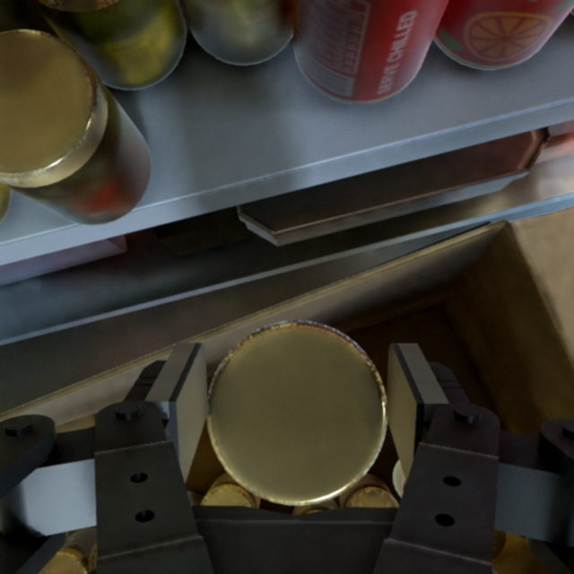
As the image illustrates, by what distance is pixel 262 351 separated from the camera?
0.16 m

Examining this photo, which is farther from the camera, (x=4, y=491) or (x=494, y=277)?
(x=494, y=277)

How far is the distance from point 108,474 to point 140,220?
0.20 meters

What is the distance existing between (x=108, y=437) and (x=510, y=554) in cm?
50.9

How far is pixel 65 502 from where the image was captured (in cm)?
10.8

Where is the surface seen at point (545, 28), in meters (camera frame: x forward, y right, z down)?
(0.226, 0.099, -0.099)

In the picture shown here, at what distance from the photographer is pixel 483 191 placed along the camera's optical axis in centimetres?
44.7

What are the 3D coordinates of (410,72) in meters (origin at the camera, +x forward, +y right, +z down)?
(0.239, 0.050, -0.087)

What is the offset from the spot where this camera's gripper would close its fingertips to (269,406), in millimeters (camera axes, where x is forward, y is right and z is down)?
(6, -7, 7)

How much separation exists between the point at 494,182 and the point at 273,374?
0.31 m

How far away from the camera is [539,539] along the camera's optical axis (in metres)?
0.11

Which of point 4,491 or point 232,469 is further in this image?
point 232,469

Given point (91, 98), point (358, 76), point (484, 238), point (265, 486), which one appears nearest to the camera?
point (265, 486)

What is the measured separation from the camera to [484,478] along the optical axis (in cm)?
8.4

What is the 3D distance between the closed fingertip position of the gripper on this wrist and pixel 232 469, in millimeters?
30

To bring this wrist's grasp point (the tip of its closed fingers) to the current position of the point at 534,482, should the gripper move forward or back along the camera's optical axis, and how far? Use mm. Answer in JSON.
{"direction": "back", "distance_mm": 50}

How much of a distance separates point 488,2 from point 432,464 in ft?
0.61

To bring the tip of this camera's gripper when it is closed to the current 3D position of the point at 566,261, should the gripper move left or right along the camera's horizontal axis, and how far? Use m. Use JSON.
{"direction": "right", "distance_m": 0.176}

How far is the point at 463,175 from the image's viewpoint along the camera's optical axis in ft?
1.33

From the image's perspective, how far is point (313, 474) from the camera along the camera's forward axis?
159mm

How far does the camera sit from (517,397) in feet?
1.64

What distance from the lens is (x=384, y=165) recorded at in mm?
291

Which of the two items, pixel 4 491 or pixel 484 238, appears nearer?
pixel 4 491

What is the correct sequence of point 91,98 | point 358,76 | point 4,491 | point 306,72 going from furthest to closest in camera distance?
point 306,72
point 358,76
point 91,98
point 4,491

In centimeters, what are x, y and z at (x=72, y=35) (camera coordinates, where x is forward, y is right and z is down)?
(22.0, -8.0, -9.4)

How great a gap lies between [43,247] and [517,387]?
38.2 centimetres
